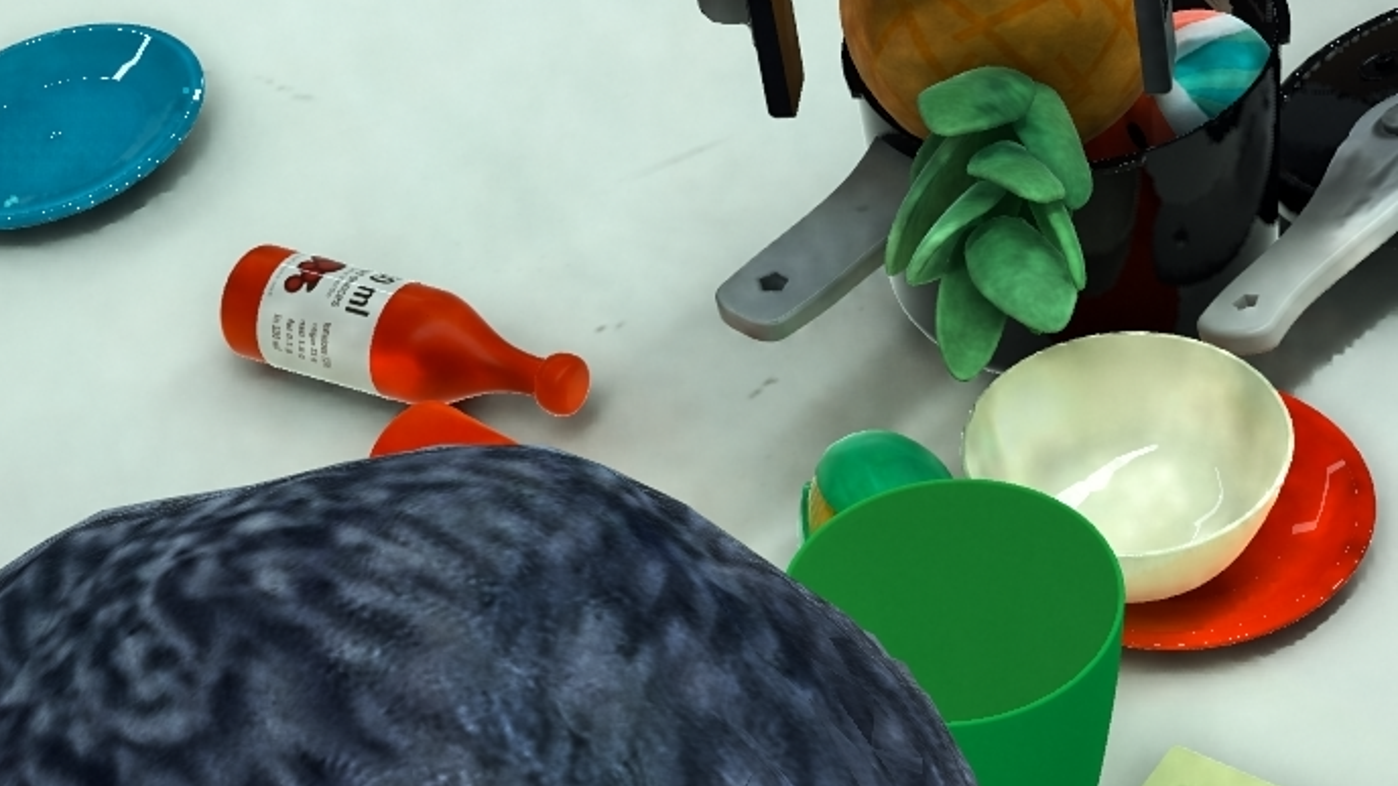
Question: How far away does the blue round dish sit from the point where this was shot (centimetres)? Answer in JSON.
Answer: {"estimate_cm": 109.2}

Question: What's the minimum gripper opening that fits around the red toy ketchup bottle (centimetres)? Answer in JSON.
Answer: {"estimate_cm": 3.2}

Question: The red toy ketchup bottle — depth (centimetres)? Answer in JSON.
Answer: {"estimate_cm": 96.1}

